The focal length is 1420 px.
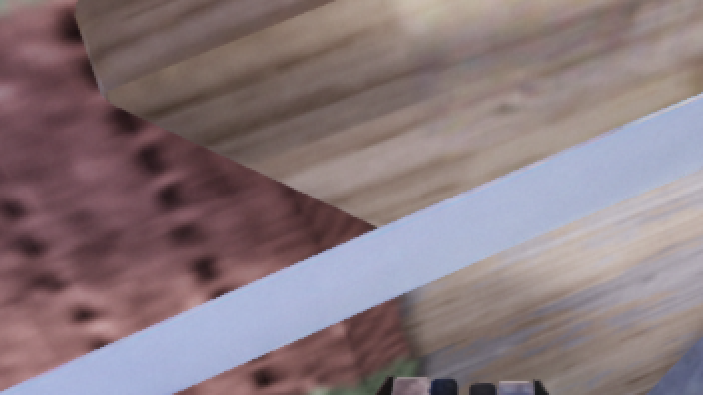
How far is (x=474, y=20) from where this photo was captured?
8.5cm

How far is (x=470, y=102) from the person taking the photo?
90 millimetres

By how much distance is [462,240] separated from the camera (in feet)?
0.29

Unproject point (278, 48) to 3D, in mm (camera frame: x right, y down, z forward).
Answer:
(-4, -8, 81)

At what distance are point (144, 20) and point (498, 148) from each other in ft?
0.08

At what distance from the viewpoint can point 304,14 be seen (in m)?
0.08

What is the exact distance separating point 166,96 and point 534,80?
0.079ft

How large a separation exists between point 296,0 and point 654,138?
0.02m

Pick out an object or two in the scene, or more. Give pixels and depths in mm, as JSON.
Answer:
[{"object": "long flat light-blue strip", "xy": [102, 378], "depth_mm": 76}]

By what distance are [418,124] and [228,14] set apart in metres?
0.01

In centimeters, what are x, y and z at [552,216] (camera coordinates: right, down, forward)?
(1.4, 0.1, 10.0)

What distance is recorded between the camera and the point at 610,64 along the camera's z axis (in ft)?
0.30

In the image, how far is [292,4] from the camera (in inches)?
3.17

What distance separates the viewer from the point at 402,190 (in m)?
0.09

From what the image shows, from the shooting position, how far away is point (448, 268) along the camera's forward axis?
102 millimetres
